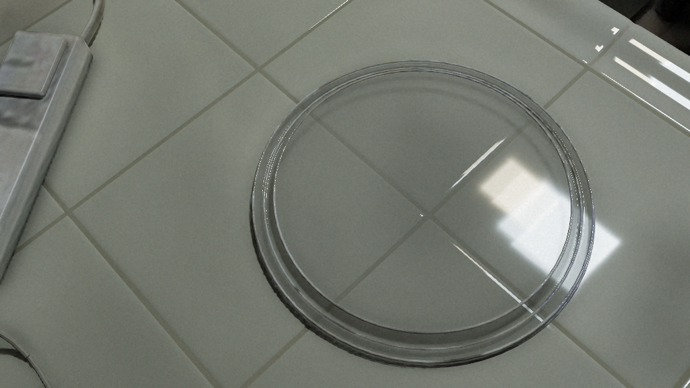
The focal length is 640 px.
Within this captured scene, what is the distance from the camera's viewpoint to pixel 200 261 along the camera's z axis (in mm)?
369

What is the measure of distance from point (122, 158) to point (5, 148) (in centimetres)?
6.7

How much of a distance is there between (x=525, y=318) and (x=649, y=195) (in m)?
0.111

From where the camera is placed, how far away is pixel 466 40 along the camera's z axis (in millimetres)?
435

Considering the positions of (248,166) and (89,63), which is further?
(89,63)

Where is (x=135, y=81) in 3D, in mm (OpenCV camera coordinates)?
(-143, -76, 433)

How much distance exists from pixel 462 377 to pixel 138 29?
0.323 meters

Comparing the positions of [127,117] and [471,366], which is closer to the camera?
[471,366]

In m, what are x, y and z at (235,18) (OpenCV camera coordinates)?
(-0.078, -0.125, 0.455)

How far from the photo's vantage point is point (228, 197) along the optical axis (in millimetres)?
388

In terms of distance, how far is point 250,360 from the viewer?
341 mm

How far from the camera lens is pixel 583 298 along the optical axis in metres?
0.348

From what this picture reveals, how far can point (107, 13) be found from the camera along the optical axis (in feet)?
1.521

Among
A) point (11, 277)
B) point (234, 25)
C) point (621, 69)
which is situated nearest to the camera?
point (11, 277)

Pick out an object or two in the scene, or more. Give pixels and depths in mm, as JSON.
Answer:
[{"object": "charging cable", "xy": [9, 339], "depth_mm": 343}, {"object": "clear round disc", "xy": [495, 190], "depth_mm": 367}]

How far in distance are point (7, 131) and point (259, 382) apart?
219mm

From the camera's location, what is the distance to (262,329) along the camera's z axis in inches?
13.74

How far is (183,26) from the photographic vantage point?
17.88 inches
